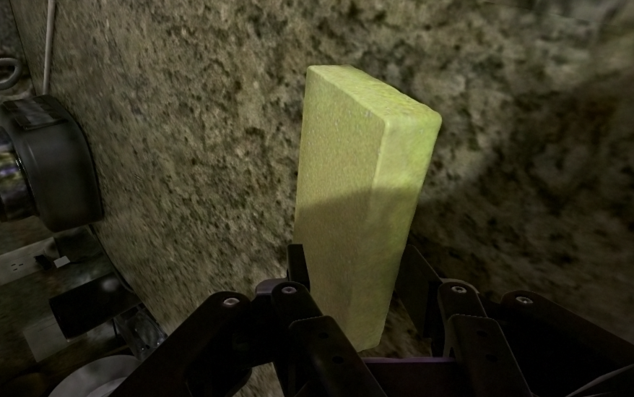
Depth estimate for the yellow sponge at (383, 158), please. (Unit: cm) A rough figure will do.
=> 12 cm
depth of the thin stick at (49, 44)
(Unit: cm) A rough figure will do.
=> 46 cm
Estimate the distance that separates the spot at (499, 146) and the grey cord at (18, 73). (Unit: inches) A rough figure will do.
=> 28 in
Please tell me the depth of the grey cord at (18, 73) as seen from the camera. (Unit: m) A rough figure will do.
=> 0.58 m
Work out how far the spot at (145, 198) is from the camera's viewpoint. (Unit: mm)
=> 417 mm
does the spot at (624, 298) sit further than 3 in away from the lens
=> yes
